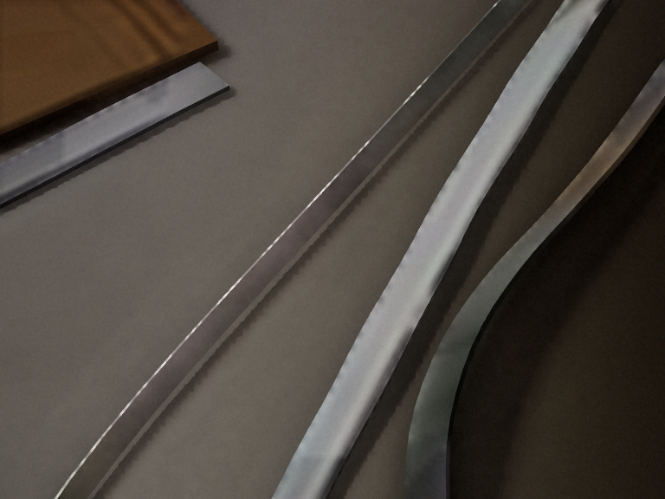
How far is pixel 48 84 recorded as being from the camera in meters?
0.596

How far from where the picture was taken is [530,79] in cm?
58.7

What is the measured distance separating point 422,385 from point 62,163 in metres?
0.119

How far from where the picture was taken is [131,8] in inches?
24.29

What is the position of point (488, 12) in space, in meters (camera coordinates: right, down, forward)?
(0.039, -0.059, 0.604)

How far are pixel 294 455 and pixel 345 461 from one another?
0.011 metres

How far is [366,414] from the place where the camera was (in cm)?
50.7

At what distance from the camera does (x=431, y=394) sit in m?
0.503

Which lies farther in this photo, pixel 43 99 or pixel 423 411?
pixel 43 99

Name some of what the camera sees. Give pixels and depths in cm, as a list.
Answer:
- flat strip (44, 171): 57.5 cm
- long narrow strip (392, 315): 52.8 cm

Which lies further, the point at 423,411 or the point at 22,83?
the point at 22,83

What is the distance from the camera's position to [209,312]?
53.0 cm

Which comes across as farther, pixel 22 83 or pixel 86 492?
pixel 22 83

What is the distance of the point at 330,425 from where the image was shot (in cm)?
50.6

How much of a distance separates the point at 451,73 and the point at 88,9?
9.7 centimetres

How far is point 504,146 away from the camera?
56.9 cm

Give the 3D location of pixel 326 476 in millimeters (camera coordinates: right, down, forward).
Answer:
(-1, 47, 495)

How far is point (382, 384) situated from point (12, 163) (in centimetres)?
11.9
